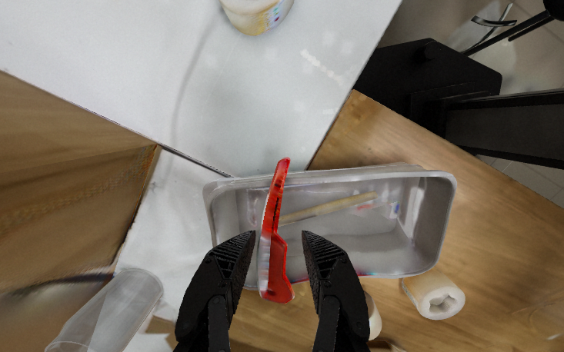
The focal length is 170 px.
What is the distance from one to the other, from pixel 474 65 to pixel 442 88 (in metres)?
0.141

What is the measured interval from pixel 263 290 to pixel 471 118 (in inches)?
26.80

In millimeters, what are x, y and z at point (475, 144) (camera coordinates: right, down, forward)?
(541, -89, 477)

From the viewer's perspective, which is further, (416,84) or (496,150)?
(416,84)

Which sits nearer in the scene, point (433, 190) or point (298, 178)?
point (298, 178)

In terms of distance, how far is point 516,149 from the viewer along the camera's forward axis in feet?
1.282

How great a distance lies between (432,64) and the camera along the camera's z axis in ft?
1.955

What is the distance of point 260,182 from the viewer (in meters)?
0.170

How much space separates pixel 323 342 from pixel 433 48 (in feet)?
2.656

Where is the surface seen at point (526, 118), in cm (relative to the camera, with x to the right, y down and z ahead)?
(52.8, -12.3, 36.6)

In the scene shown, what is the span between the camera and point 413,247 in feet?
0.717

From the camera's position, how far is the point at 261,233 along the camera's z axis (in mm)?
170

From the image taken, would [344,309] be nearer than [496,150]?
Yes

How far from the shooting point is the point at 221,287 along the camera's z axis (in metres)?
0.100

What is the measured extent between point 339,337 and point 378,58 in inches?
30.22

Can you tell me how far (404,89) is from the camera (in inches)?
24.47

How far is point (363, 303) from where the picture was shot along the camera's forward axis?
0.090 meters
